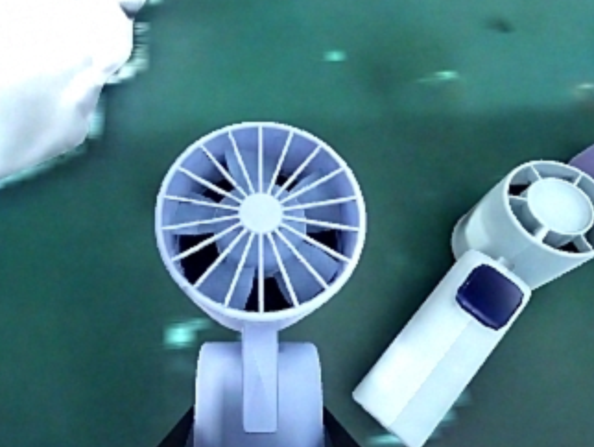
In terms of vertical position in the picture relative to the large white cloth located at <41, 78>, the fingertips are further down.
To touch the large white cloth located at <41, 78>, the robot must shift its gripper 0.14 meters to the left, 0.12 meters up and 0.17 meters forward.
